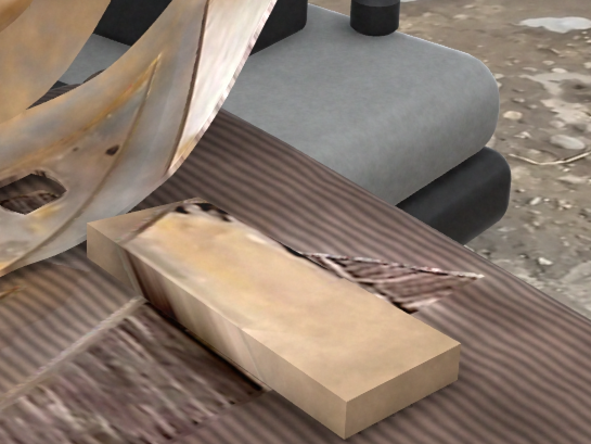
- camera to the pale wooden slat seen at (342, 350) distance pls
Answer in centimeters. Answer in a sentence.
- The distance between the camera and the pale wooden slat seen at (342, 350) comes out to 77.5 centimeters.
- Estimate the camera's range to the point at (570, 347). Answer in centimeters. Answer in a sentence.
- As far as I can tell, the point at (570, 347) is 81.5 centimeters from the camera.
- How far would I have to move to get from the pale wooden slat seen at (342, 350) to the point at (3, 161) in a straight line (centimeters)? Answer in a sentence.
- The vector from the pale wooden slat seen at (342, 350) to the point at (3, 161) has a length of 22.0 centimeters.
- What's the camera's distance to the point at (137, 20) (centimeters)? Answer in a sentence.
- The distance between the lens and the point at (137, 20) is 163.5 centimeters.
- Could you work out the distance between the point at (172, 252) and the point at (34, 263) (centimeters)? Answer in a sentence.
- The real-world distance between the point at (172, 252) and the point at (34, 263) is approximately 6.3 centimeters.
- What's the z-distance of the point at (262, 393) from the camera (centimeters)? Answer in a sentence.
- From where the picture was taken, the point at (262, 393) is about 77.9 centimeters away.
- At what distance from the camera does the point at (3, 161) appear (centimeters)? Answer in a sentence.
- From the viewpoint of this photo, the point at (3, 161) is 92.2 centimeters away.
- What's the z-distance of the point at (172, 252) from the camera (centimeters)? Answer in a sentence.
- The distance between the camera and the point at (172, 252) comes out to 83.6 centimeters.
